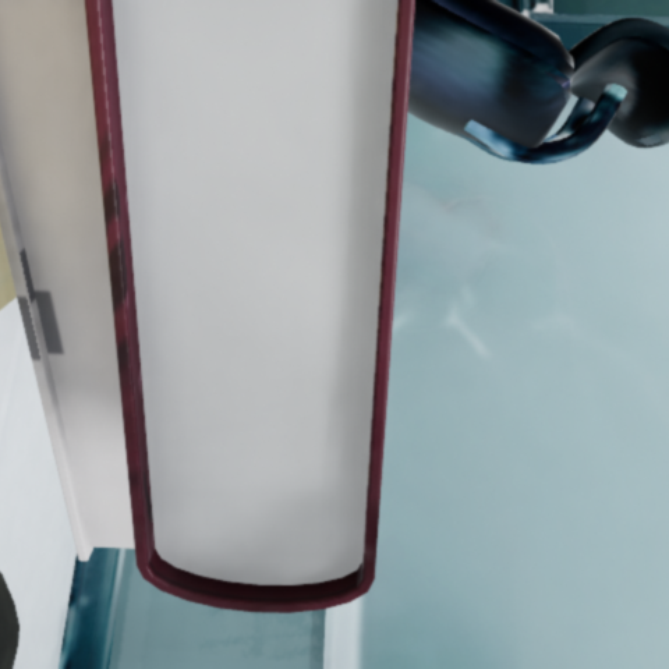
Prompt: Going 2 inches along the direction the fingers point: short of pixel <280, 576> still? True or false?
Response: False.

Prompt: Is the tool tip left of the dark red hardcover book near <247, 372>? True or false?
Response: False.

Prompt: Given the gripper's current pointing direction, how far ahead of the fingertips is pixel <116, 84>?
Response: 1.5 inches.

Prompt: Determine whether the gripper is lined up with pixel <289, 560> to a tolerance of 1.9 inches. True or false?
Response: True.

